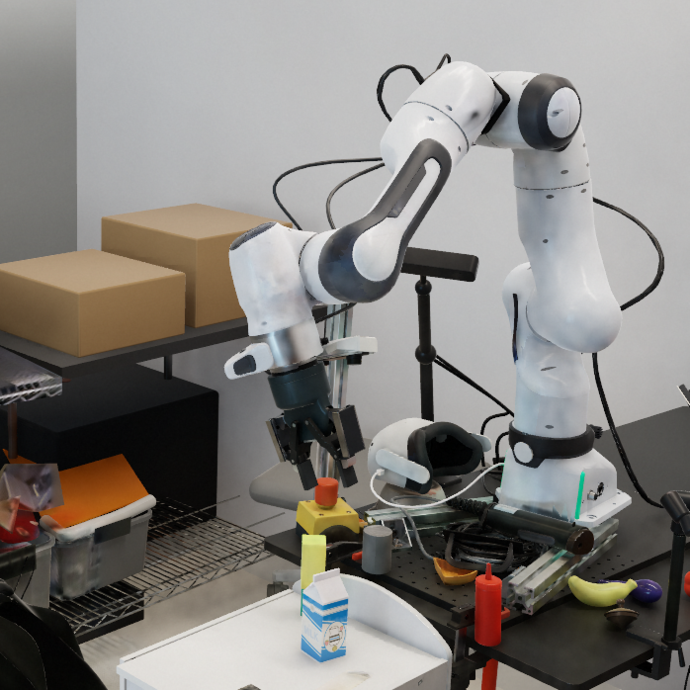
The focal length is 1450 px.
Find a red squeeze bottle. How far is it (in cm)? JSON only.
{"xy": [491, 615], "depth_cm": 195.3}
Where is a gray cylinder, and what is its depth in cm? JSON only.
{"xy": [373, 546], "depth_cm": 214.4}
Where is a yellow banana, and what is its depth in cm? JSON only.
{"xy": [619, 590], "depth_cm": 208.1}
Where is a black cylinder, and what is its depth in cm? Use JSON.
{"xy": [572, 539], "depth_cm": 211.0}
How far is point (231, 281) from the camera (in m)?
3.51
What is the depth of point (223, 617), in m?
1.79
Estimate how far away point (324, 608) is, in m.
1.67
